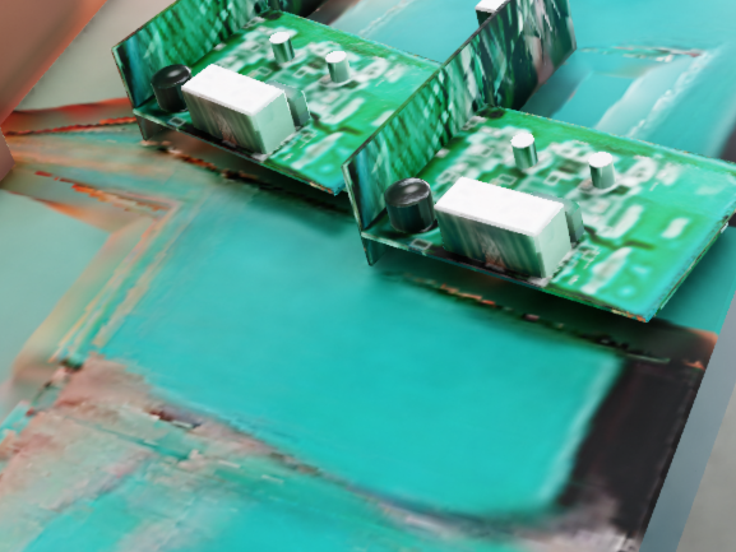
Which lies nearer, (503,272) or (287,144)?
(503,272)

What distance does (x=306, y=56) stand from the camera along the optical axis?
536 millimetres

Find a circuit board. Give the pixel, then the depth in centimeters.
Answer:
(633, 249), 44.1 centimeters

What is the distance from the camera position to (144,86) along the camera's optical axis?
0.536m

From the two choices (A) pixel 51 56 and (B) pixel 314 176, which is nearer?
(B) pixel 314 176

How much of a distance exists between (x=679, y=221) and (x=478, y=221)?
0.048m

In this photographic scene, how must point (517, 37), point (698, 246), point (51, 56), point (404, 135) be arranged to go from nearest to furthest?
point (698, 246), point (404, 135), point (517, 37), point (51, 56)

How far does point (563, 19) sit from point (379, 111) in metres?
0.060

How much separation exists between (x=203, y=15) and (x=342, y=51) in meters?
0.049

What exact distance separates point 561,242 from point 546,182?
0.099 feet

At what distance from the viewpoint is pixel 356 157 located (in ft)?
1.508

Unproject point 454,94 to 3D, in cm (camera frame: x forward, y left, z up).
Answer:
(48.7, -2.3, 4.8)

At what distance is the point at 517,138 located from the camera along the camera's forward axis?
473mm

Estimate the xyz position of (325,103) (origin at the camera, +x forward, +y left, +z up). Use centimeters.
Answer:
(51.6, 1.2, 4.8)

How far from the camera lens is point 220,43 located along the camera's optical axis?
21.74 inches

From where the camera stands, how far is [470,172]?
478mm

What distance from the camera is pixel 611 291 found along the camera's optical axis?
432 mm

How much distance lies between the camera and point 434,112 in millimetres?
482
